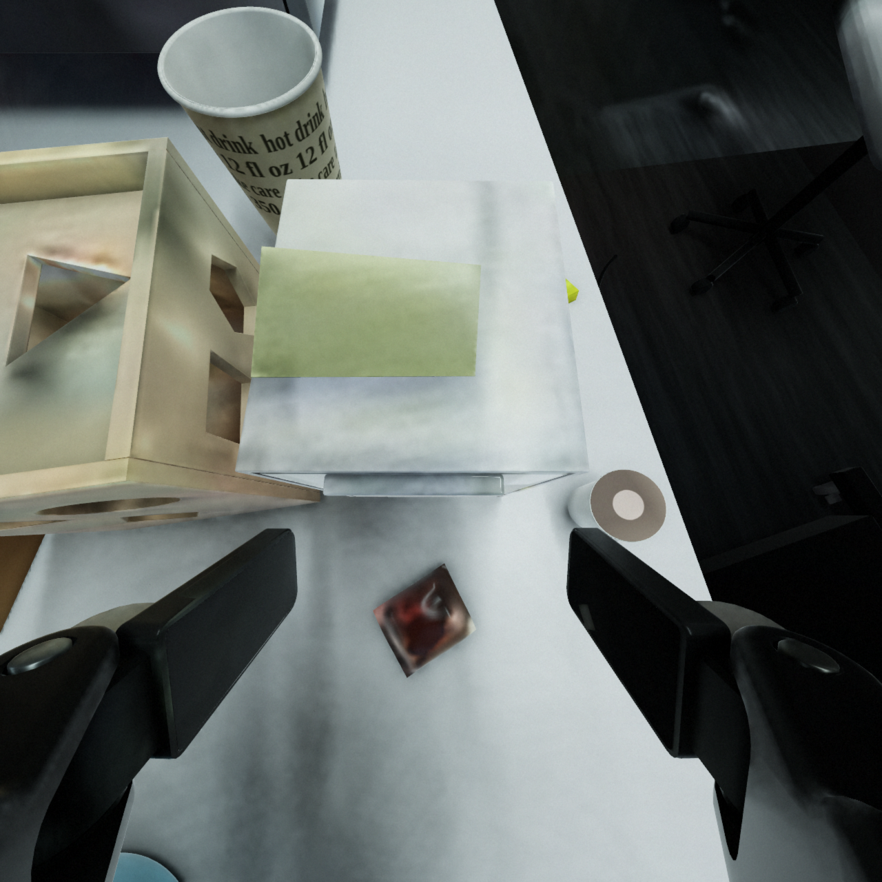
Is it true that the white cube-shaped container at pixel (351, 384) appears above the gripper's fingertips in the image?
Yes
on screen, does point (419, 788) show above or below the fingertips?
Below
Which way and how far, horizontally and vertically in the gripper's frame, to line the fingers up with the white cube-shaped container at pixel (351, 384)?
Left 0.028 m and up 0.051 m
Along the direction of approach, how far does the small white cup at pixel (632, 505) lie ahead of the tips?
0.084 m
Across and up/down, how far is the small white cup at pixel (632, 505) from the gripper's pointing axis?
Right 0.117 m and down 0.015 m
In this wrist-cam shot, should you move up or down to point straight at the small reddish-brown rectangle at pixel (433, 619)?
Down
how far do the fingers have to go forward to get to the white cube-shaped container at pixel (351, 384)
0.016 m
